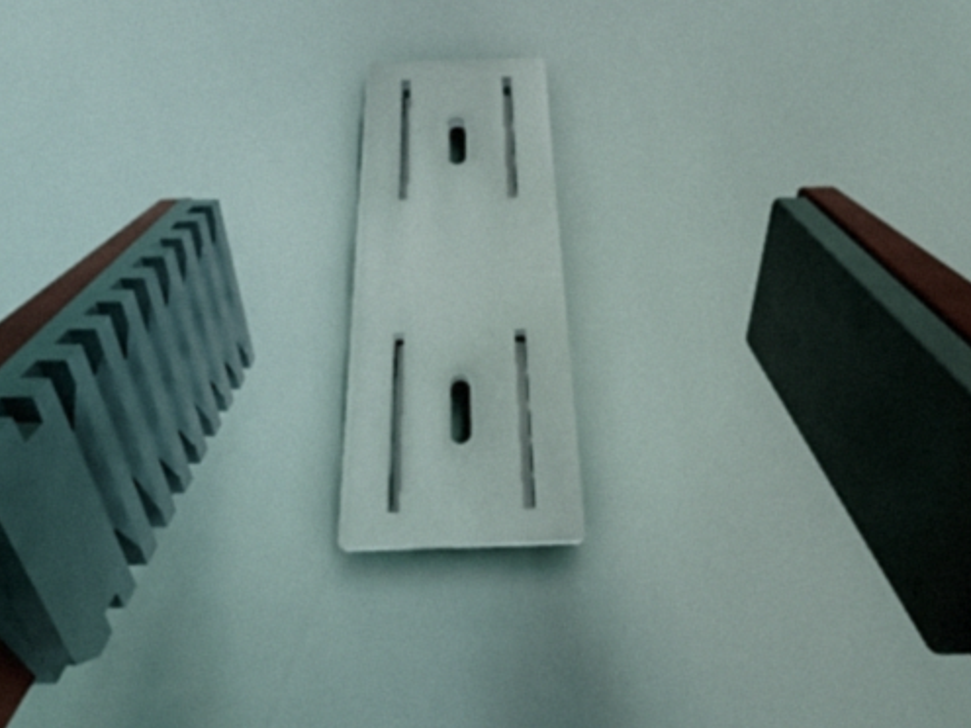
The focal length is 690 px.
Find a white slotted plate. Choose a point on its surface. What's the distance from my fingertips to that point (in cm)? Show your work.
Where the fingertips would meet: pixel (497, 275), depth ≈ 7.8 cm
White slotted plate: pixel (488, 263), depth ≈ 13.6 cm
Ahead = object depth - fingertip depth = 13.6 - 7.8 = 5.8 cm
Right of the fingertips ≈ -0.1 cm
Down from the fingertips ≈ -0.6 cm
Total distance = sqrt(ahead^2 + right^2 + down^2) = sqrt(5.8^2 + (-0.1)^2 + (-0.6)^2) = 5.8 cm
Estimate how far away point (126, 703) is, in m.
0.111
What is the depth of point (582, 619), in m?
0.115
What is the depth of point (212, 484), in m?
0.126
